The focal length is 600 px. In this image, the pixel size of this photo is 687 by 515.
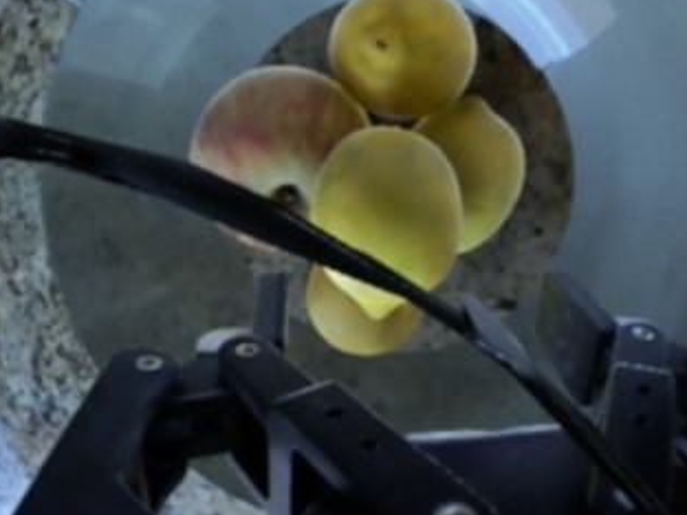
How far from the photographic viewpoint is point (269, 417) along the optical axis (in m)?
0.097

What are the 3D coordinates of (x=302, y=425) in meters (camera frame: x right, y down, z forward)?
(-0.006, 0.025, 0.089)

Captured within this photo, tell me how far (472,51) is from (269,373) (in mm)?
173

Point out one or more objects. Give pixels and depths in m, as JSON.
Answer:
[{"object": "yellow lemon", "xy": [377, 45], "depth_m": 0.216}]

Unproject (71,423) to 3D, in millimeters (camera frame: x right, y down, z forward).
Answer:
(-43, 28, 88)

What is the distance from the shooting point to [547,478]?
3.37 inches

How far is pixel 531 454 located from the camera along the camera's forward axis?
3.60 inches

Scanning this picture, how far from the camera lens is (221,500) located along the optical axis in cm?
38.3

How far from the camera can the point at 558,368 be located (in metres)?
0.151

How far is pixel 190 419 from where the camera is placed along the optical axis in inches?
4.30

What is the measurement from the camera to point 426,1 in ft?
0.708

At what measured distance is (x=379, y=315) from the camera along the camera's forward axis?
0.227 metres

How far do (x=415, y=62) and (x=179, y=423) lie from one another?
0.162 m

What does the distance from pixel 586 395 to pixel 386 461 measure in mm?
75
